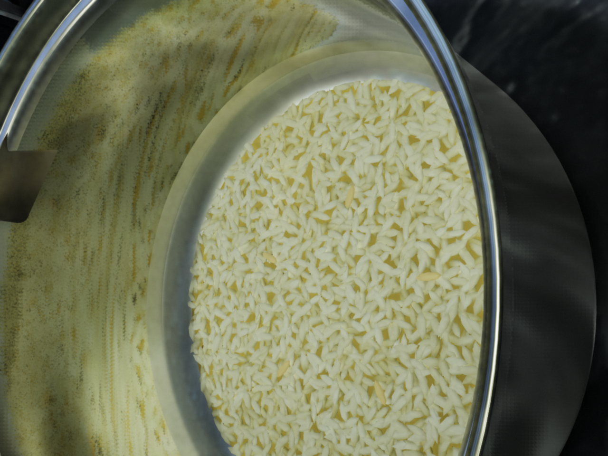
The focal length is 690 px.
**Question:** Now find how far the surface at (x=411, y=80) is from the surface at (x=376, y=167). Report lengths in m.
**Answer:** about 0.029 meters

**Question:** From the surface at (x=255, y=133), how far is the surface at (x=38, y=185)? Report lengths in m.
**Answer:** about 0.077 meters

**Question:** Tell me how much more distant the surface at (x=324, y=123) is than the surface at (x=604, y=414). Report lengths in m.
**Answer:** about 0.051 meters

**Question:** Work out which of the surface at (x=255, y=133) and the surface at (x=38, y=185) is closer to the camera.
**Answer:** the surface at (x=38, y=185)

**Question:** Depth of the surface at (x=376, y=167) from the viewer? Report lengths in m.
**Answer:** about 0.218 meters

